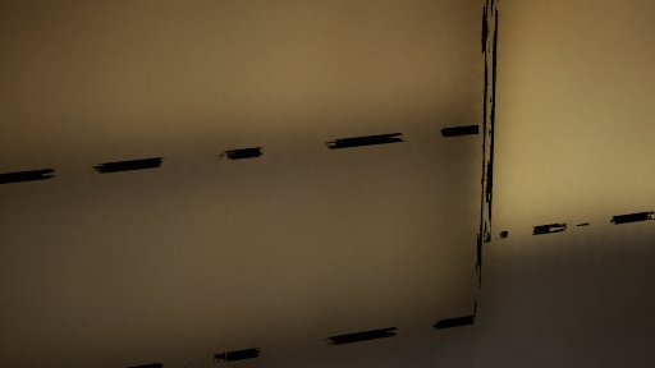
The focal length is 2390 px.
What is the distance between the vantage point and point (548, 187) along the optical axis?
145.25 inches

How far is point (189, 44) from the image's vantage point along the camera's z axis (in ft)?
10.886

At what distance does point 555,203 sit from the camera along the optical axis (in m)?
3.704

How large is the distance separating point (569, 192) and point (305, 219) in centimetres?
47.6

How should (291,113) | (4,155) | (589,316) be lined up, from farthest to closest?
(589,316), (291,113), (4,155)

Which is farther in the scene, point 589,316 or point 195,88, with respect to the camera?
point 589,316

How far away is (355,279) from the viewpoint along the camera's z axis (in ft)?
11.606

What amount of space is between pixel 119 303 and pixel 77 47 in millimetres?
371

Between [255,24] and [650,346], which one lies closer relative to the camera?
[255,24]

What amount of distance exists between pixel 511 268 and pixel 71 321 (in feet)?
2.437

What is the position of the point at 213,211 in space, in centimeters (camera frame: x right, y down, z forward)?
(-16.2, 3.9, 339.0)

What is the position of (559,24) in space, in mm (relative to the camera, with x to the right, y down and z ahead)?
(353, -242, 3640)

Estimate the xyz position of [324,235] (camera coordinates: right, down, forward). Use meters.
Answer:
(-0.005, 0.076, 3.495)

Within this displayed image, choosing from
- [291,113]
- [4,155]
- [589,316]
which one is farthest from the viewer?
[589,316]

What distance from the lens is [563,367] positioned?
3.775 m

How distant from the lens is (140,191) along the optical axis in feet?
10.902

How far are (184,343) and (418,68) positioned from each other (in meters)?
0.534

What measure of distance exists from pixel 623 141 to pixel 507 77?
256 millimetres

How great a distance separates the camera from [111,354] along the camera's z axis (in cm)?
335.1

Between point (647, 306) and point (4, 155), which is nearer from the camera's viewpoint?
point (4, 155)

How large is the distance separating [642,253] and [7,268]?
109.8cm

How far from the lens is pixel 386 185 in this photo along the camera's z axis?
3.534m

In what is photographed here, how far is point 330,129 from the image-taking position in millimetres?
3464
